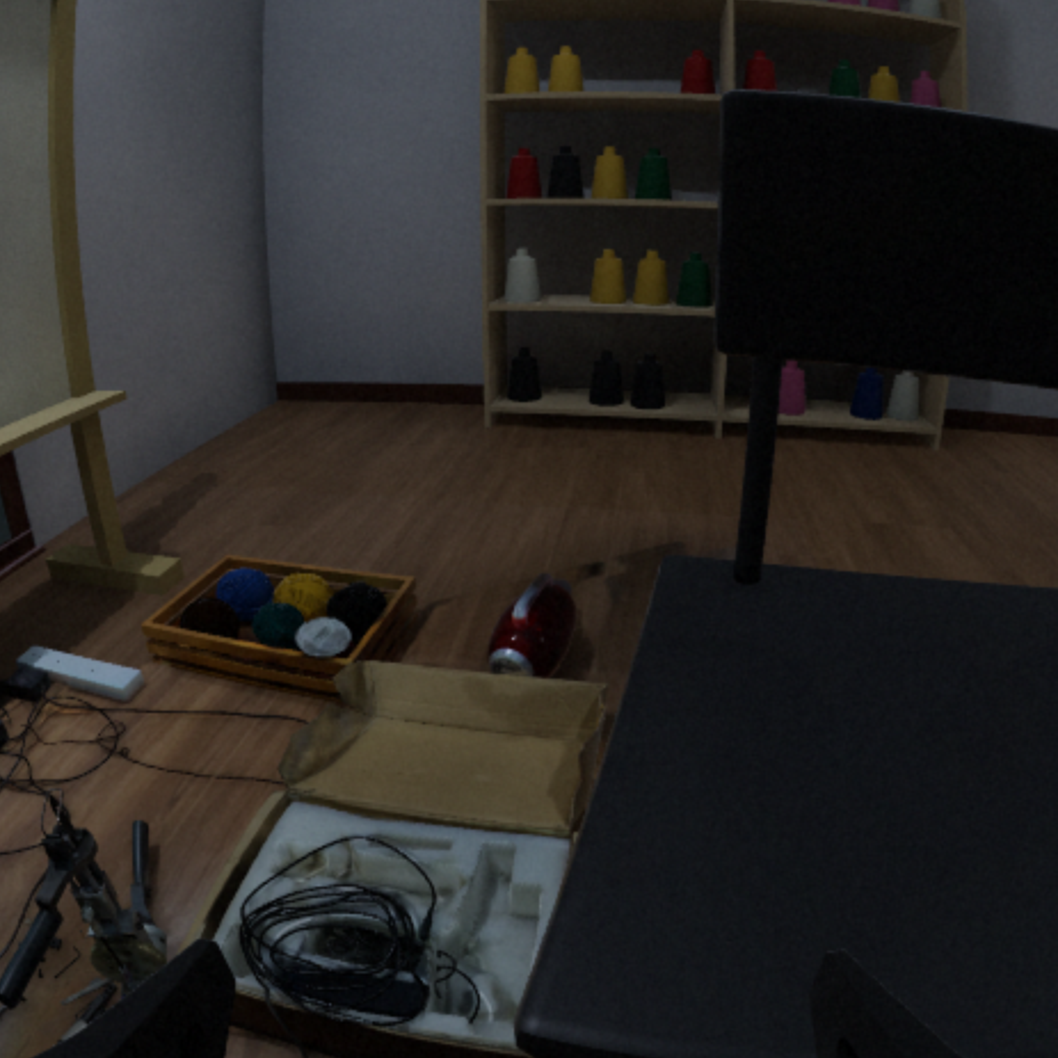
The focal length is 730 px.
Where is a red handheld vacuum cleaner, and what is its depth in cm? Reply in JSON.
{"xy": [549, 602], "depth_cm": 118.4}
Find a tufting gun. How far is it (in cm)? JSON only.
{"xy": [124, 949], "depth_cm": 51.4}
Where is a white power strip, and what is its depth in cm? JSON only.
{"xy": [103, 675], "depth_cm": 108.8}
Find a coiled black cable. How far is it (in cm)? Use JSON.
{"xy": [428, 924], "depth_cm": 63.8}
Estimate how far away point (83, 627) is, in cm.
128.0
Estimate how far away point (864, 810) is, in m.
0.315
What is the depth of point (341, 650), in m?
1.108
